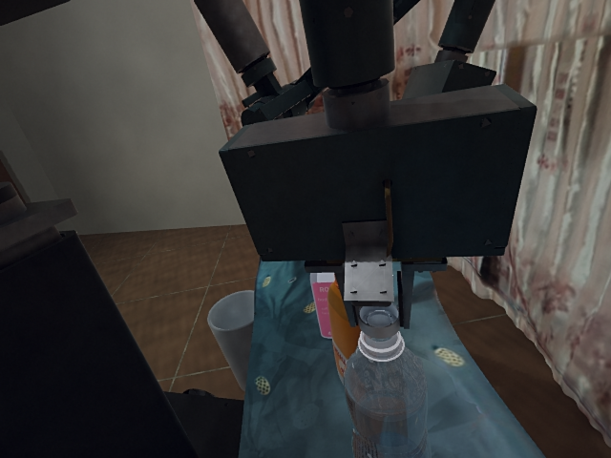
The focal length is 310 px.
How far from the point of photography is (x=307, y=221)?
185mm

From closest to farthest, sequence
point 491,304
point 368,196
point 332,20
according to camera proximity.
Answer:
point 332,20 → point 368,196 → point 491,304

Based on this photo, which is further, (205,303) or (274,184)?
(205,303)

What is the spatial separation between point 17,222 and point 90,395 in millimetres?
168

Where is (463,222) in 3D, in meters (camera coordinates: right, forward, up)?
(0.085, 0.165, 0.003)

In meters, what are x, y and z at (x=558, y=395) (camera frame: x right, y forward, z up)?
(0.708, 0.856, -0.467)

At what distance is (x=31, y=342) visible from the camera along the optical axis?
24.1cm

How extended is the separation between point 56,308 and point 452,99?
13.10 inches

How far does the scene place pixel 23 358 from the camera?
0.770 feet

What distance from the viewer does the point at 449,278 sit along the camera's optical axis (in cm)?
140.0

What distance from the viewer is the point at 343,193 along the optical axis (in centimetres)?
16.8

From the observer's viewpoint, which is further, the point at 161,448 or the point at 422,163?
the point at 161,448

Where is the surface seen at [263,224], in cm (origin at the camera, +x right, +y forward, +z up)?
(-2.7, 19.3, 0.3)

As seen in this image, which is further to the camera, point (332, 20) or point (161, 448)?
point (161, 448)

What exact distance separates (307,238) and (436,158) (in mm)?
86

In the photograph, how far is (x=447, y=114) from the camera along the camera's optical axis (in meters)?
0.141

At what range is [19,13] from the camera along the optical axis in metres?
0.286

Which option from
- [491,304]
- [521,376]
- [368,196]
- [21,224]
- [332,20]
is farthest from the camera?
[491,304]

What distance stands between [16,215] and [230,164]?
0.207m

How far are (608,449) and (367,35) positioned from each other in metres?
1.099

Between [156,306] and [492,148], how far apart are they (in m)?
1.762

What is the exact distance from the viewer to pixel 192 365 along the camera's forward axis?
1.190 metres

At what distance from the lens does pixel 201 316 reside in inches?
57.62
